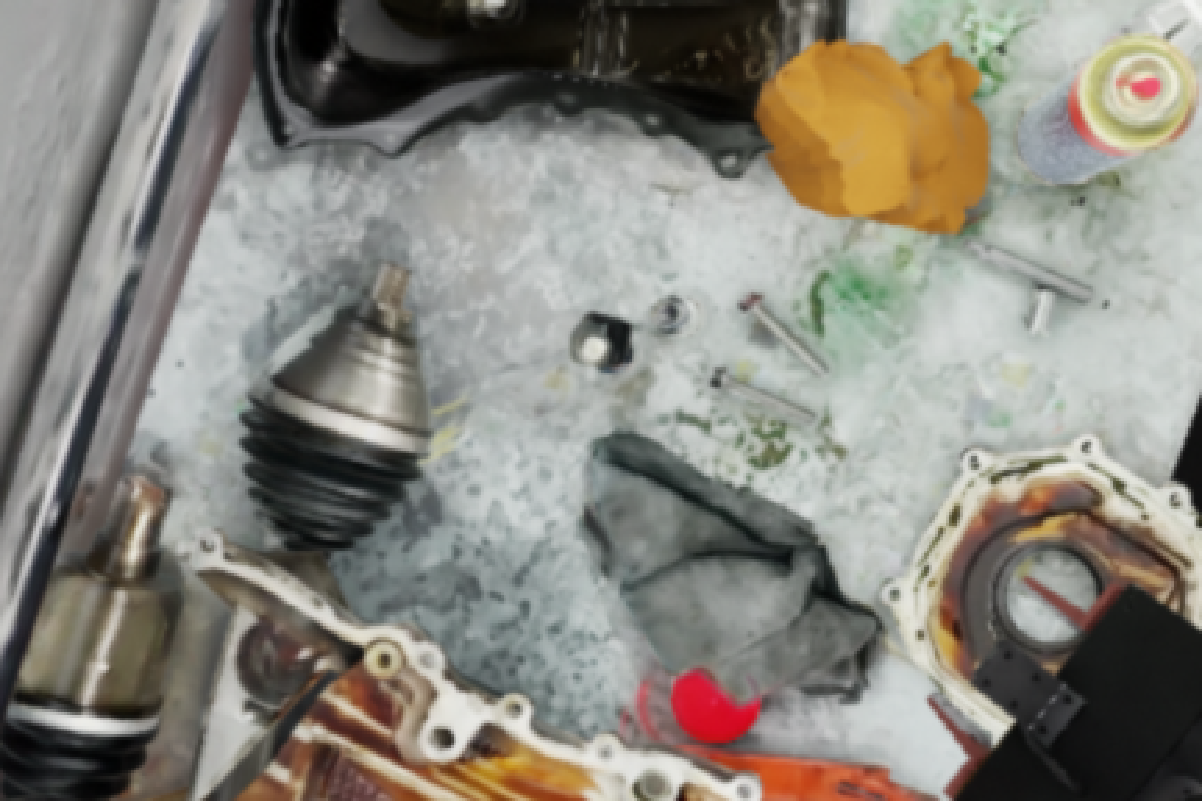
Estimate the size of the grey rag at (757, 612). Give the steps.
Real size ≈ 17.6 cm
Opposite edges: (601, 522), (867, 676)
Size in the image = √((867 − 601)² + (676 − 522)²) = 307 px
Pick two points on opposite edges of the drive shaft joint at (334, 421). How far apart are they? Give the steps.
Real size ≈ 13.4 cm
Opposite edges: (322, 309), (349, 550)
Size in the image = √((349 − 322)² + (550 − 309)²) = 243 px
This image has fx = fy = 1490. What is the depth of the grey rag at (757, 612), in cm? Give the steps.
Depth = focal length × real size / size in the image = 1490 × 17.6 / 307 = 85.4 cm
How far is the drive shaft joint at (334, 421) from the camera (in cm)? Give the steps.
Depth = focal length × real size / size in the image = 1490 × 13.4 / 243 = 82.2 cm
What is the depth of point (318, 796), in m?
0.752
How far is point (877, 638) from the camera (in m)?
0.853
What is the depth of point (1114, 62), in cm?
69.2
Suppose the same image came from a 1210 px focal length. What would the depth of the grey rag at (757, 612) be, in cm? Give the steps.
Depth = focal length × real size / size in the image = 1210 × 17.6 / 307 = 69.4 cm
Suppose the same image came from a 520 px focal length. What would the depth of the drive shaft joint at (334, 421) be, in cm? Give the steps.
Depth = focal length × real size / size in the image = 520 × 13.4 / 243 = 28.7 cm
